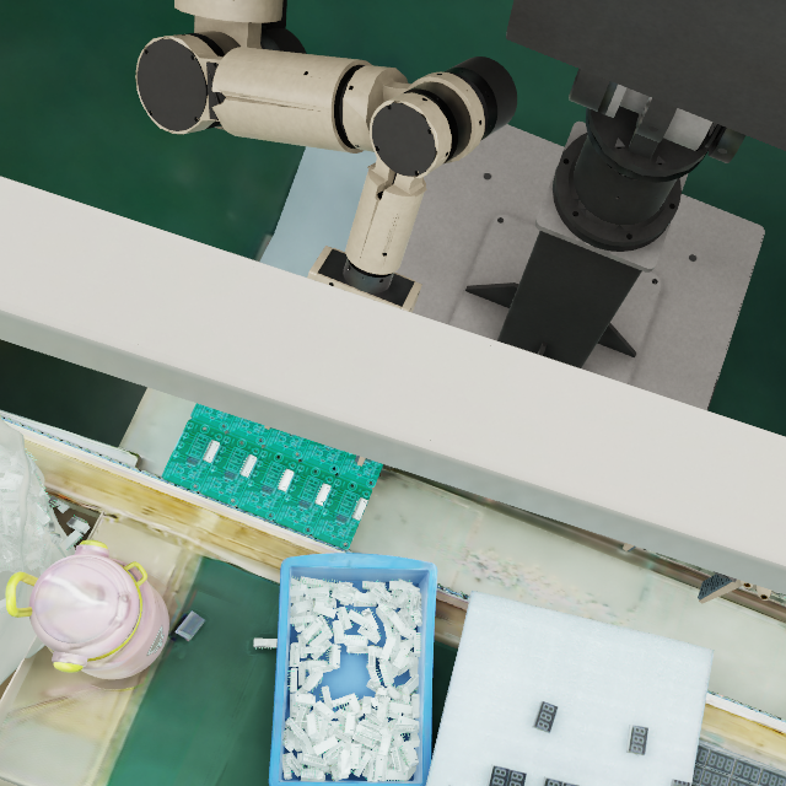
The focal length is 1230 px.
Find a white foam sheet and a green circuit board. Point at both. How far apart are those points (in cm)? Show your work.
White foam sheet: pixel (597, 710), depth ~ 103.5 cm
Green circuit board: pixel (301, 513), depth ~ 113.2 cm
Gap across the image ~ 30.9 cm
Depth gap = 113.2 - 103.5 = 9.7 cm
Straight-line distance = sqrt(gap across the image**2 + depth gap**2) = sqrt(30.9**2 + 9.7**2) = 32.4 cm
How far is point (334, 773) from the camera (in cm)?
104.1
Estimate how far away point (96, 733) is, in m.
1.046
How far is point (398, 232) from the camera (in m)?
0.893
